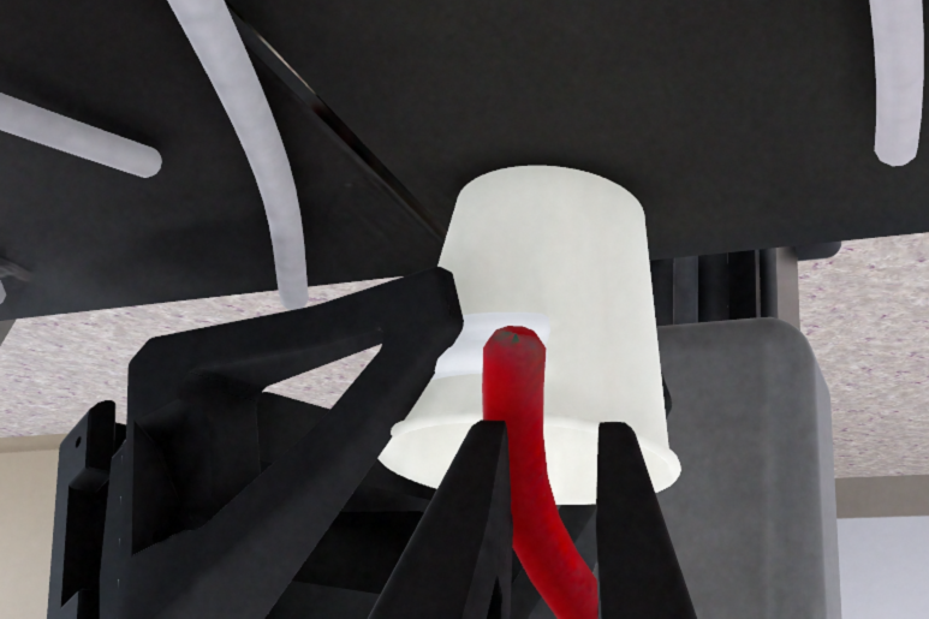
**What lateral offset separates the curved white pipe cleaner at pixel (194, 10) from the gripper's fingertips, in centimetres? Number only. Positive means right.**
-5.2

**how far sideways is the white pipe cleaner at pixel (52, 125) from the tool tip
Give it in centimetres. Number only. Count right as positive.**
-9.2

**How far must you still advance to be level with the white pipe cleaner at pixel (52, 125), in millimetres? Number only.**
83

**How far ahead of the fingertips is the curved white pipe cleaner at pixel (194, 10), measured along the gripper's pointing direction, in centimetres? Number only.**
6.4

